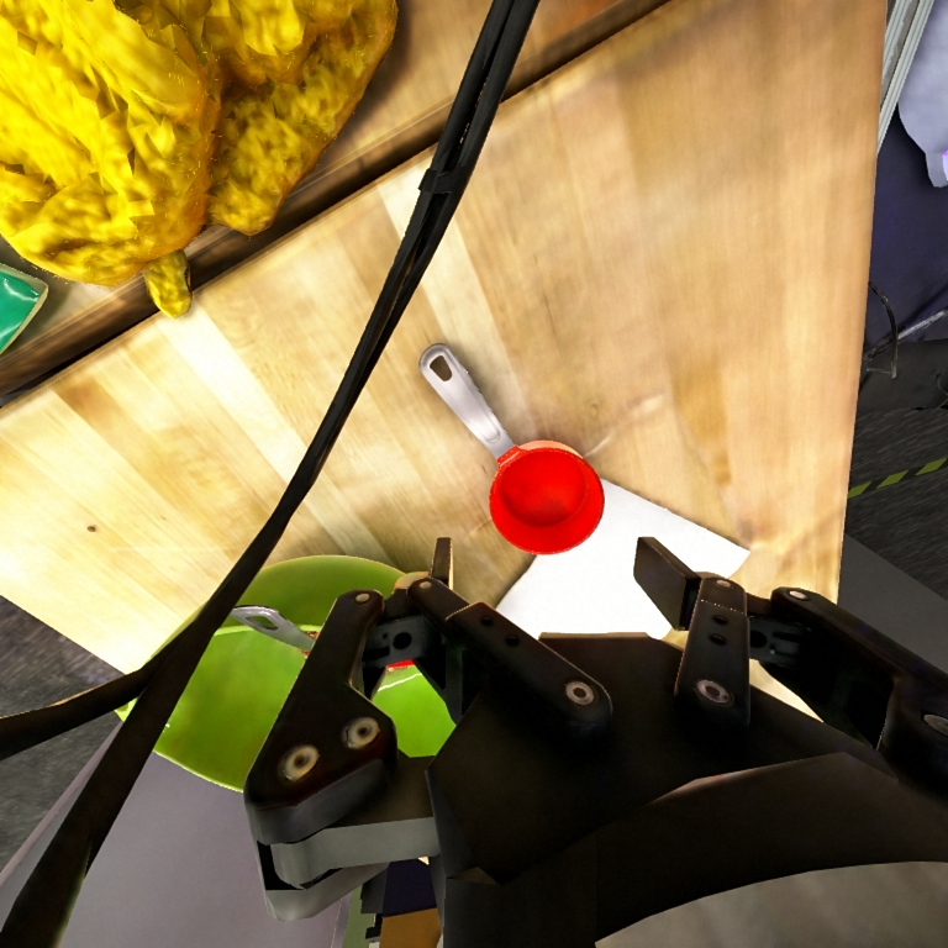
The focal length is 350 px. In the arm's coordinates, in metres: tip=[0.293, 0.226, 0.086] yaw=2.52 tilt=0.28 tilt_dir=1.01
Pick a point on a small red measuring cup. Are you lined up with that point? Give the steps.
Small red measuring cup: at (558, 488)
Spot straight below the gripper: (522, 486)
Offset right in the picture ≈ 0.022 m
Offset up in the picture ≈ 0.001 m
Picture right, in the arm's axes = (cos(yaw), sin(yaw)) = (cos(2.52), sin(2.52)) = (-0.813, 0.582)
Picture up, in the arm's axes = (-sin(yaw), cos(yaw)) = (-0.582, -0.813)
Move = offset right × picture right + offset up × picture up = 0.022 × (-0.813, 0.582) + 0.001 × (-0.582, -0.813) = (-0.018, 0.012) m
New position = tip + move = (0.293, 0.226) + (-0.018, 0.012) = (0.275, 0.238) m
Distance to move = √((-0.018)² + 0.012²) = 0.022 m
Lined up (within 0.02 m)? 0.022 ≥ 0.02, so no
